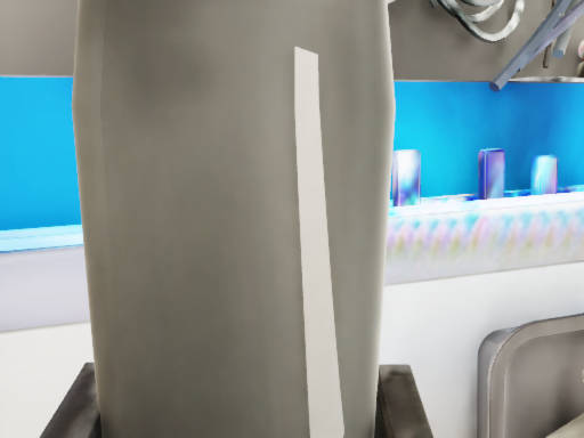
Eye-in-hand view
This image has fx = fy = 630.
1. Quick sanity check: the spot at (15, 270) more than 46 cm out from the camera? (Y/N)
N
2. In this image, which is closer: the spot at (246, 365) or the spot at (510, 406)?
spot at (246, 365)
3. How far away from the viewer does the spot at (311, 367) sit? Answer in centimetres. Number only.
8.5
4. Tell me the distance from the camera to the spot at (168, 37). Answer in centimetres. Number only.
8.1
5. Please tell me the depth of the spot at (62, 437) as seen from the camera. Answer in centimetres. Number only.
9.2
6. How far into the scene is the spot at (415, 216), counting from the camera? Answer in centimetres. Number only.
26.6
